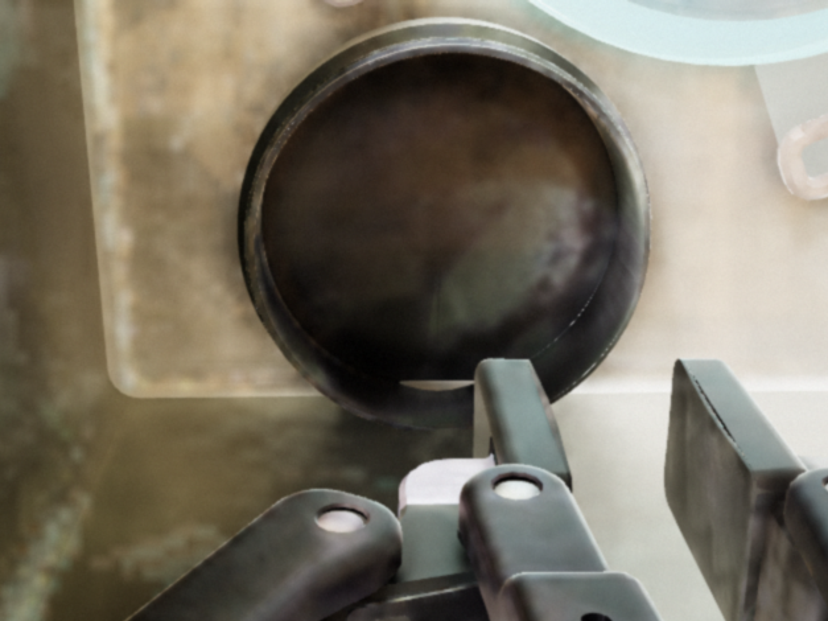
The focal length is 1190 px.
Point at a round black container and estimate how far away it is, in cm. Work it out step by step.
Pixel: (427, 132)
Edge pixels: (236, 223), (651, 223)
Span in the image = 651 - 236 = 415 px
Real span ≈ 9.2 cm
Distance from the camera = focal length · real span / span in the image = 1190 · 9.2 / 415 = 26.4 cm
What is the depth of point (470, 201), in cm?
28.7
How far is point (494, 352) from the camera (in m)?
0.300
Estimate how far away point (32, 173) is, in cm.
23.2
